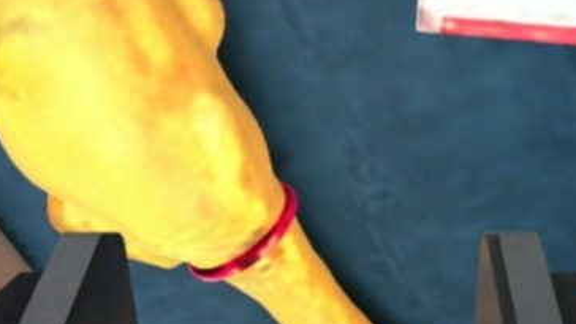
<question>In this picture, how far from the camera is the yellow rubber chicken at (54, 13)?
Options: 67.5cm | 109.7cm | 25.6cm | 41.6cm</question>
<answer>25.6cm</answer>
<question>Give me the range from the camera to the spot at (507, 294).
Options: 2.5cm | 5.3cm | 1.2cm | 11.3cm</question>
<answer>11.3cm</answer>
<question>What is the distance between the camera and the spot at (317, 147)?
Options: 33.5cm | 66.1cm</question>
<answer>33.5cm</answer>
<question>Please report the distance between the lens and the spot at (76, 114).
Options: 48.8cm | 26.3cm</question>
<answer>26.3cm</answer>
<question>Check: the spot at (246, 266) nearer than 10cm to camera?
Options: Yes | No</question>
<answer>No</answer>
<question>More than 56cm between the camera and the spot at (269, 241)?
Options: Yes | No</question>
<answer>No</answer>
